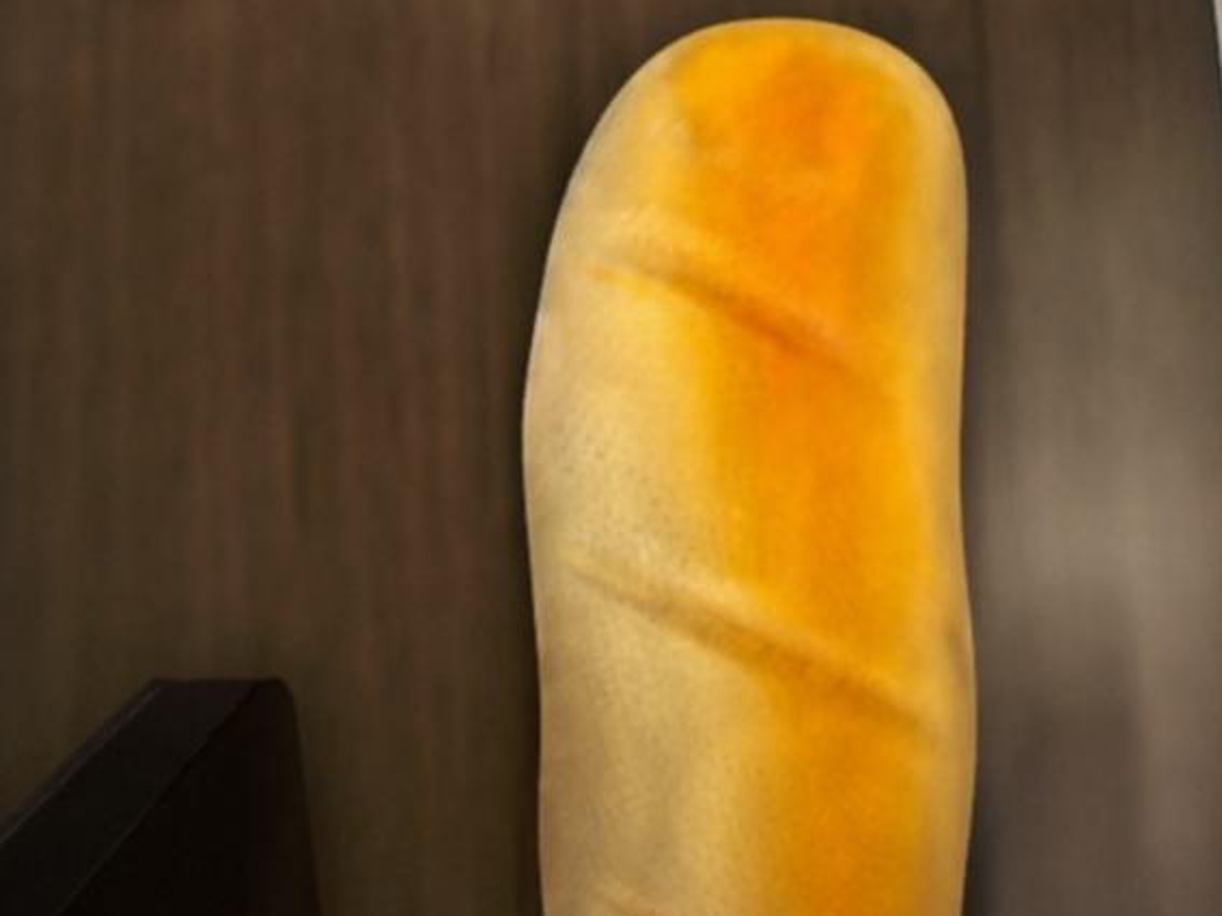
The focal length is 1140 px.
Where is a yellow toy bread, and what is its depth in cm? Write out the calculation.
Location: (740, 406)
Edge pixels: (528, 540), (961, 532)
Apparent span = √((961 − 528)² + (540 − 532)²) = 433 px
True span ≈ 3.0 cm
Depth = focal length × true span ÷ apparent span = 1140 × 3.0 ÷ 433 = 7.9 cm
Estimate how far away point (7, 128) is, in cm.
9.9
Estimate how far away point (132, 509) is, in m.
0.096
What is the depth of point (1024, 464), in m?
0.096
